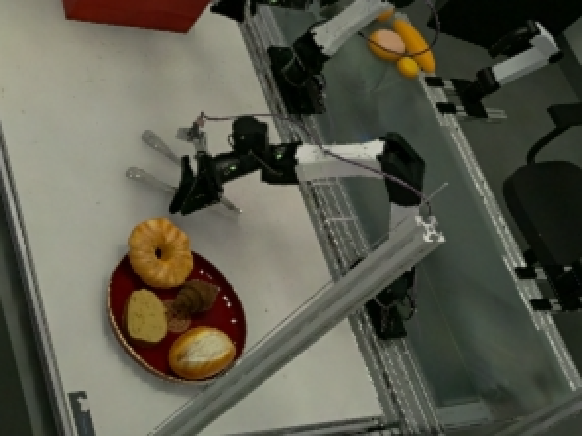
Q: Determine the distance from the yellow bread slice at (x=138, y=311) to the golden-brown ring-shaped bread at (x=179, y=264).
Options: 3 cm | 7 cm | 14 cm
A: 14 cm
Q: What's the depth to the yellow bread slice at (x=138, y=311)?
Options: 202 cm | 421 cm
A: 202 cm
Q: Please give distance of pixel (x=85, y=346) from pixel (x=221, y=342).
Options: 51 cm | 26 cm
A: 26 cm
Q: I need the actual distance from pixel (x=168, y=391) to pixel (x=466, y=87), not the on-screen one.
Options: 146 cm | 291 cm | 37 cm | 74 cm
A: 146 cm
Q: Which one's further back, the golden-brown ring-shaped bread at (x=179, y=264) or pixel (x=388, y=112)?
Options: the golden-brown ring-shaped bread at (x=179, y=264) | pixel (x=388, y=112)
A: pixel (x=388, y=112)
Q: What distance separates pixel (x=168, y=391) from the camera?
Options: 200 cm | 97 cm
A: 200 cm
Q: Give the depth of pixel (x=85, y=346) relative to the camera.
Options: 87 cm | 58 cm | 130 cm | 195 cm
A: 195 cm
